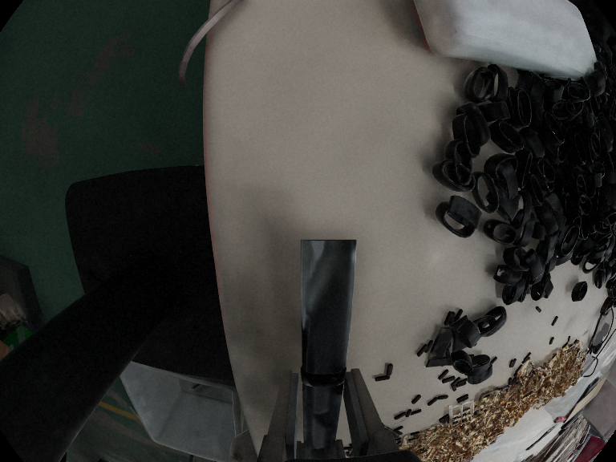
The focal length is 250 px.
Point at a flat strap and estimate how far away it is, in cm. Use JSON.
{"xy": [317, 278], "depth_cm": 9.7}
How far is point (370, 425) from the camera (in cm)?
7.4
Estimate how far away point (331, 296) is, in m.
0.099
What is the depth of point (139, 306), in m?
0.397
